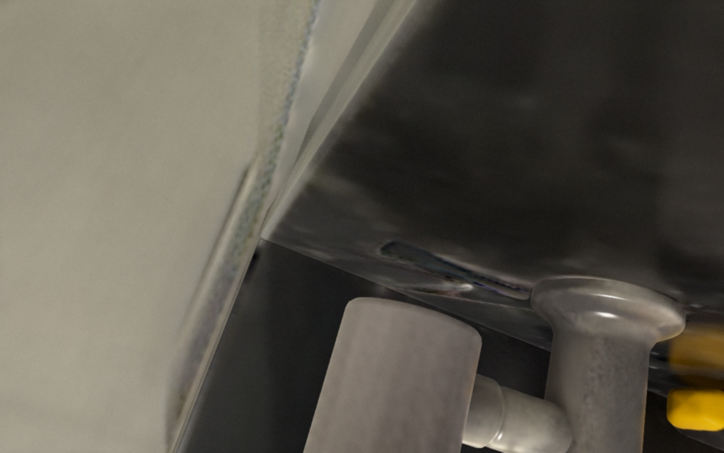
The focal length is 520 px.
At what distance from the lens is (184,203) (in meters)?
0.215

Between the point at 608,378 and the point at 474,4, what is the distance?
4.46 inches

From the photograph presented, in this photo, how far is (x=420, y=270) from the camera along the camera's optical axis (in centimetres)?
18.3

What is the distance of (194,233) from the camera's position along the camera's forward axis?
8.41 inches

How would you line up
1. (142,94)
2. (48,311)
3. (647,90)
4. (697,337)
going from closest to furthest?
(647,90) < (697,337) < (48,311) < (142,94)

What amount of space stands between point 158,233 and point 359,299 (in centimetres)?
13.6

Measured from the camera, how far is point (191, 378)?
199mm

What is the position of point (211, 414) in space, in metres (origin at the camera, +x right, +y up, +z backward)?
(-0.052, -0.065, -0.180)

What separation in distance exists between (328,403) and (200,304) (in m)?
0.127

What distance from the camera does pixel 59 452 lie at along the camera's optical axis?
178 millimetres

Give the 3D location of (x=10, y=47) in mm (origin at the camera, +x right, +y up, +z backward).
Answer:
(-142, 72, -208)

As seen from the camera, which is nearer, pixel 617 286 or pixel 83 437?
pixel 617 286

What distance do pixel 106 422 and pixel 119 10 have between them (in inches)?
6.76

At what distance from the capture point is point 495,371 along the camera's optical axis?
22.2cm

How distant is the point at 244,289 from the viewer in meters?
0.195

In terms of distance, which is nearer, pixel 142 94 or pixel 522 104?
pixel 522 104

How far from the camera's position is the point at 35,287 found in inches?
7.44
